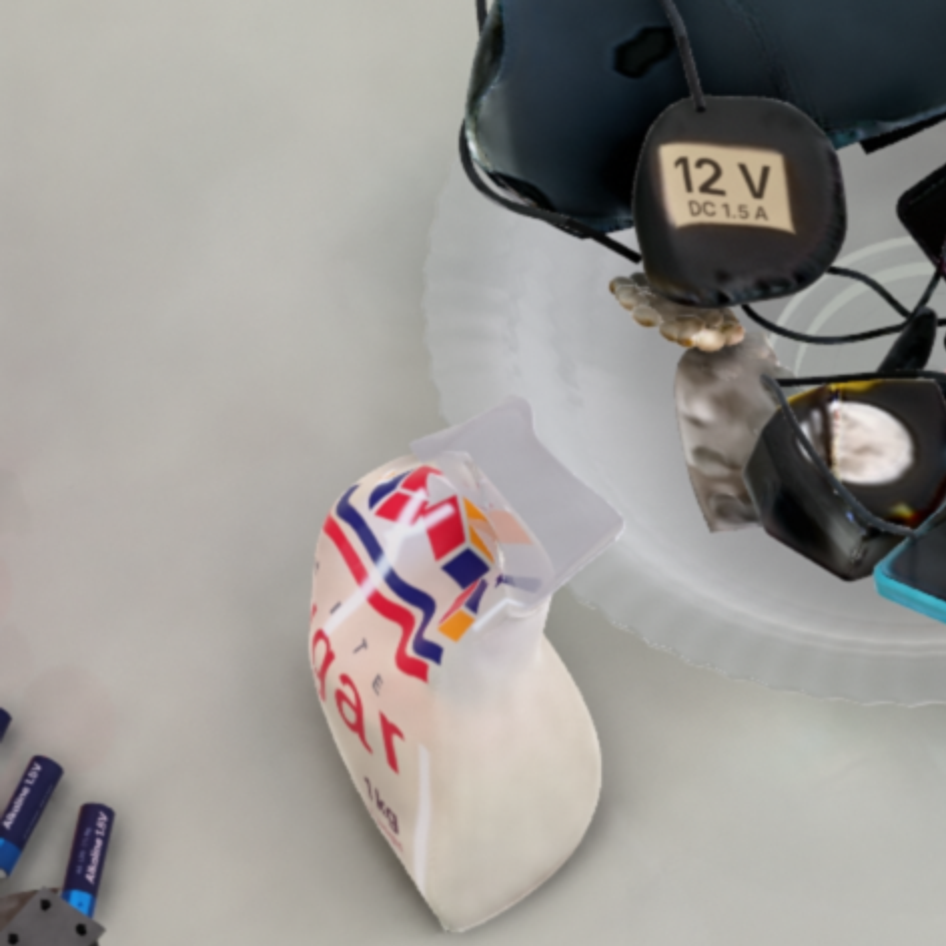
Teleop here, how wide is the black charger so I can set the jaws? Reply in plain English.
Somewhere near 0.09 m.

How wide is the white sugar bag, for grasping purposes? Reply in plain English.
Around 0.10 m, I'd say.

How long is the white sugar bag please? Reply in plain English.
Around 0.19 m, longest side.

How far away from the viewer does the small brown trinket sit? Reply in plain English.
Maybe 1.86 m.

